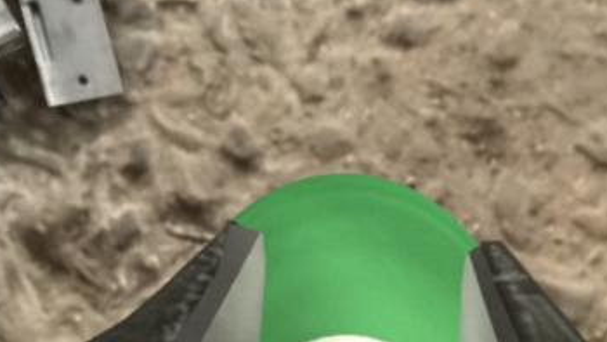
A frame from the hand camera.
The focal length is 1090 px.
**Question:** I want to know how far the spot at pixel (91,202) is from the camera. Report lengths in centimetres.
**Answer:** I'd estimate 47.8 centimetres.

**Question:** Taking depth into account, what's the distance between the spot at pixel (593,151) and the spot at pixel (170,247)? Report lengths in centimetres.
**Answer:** approx 19.0 centimetres

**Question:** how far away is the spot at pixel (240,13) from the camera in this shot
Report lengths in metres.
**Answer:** I'd say 0.483 metres.

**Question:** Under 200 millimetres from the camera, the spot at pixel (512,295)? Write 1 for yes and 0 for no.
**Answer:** 1

